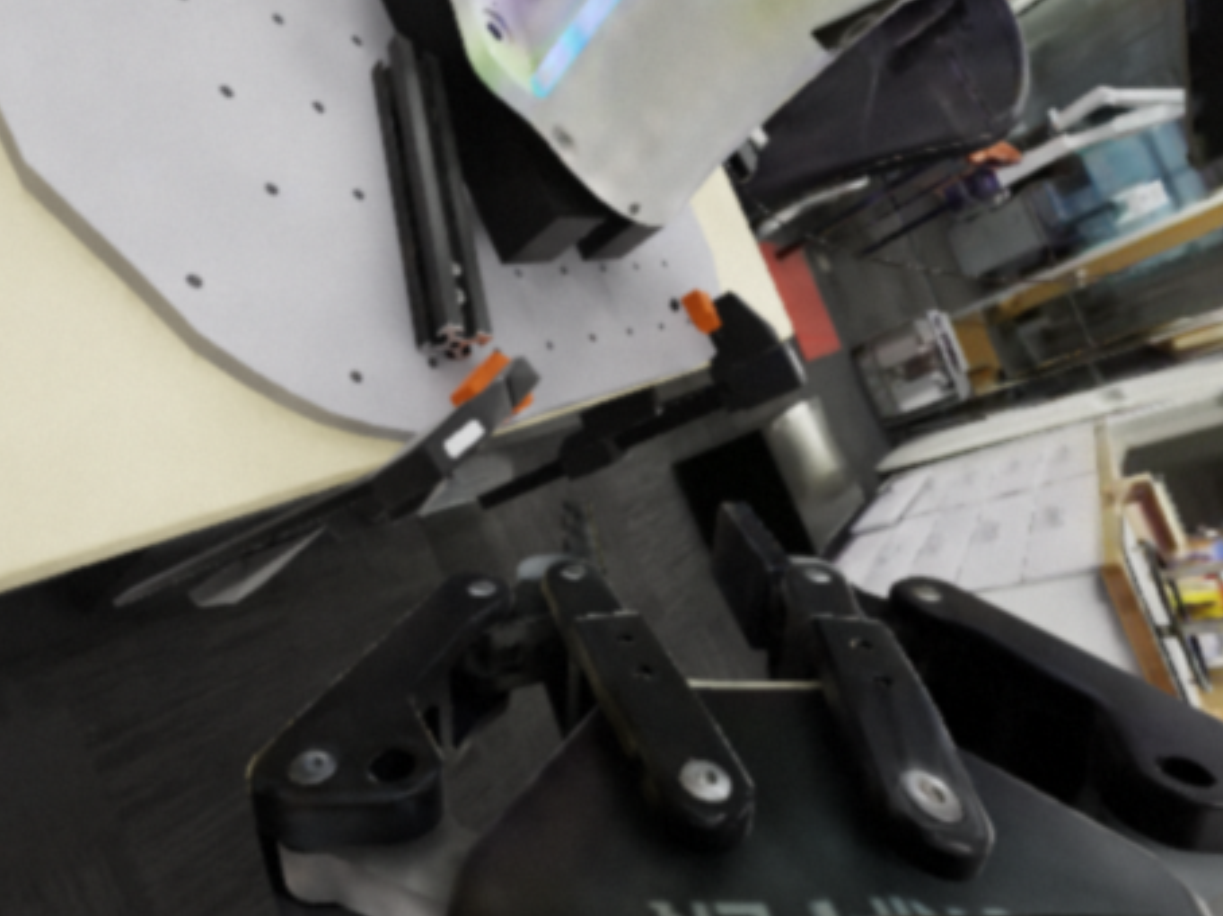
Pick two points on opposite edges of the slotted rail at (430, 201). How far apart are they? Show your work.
Physical span ≈ 15.5 cm
Endpoints: (403, 38), (457, 360)
Span in pixels = √((457 - 403)² + (360 - 38)²) = 326 px
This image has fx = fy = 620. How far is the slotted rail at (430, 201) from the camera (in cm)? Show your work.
Depth = focal length · physical span / span in pixels = 620 · 15.5 / 326 = 29.5 cm
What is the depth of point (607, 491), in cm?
162.5
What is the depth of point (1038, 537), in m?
1.654
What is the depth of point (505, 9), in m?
0.268
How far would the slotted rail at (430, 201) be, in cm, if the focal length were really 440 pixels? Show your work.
Depth = focal length · physical span / span in pixels = 440 · 15.5 / 326 = 20.9 cm
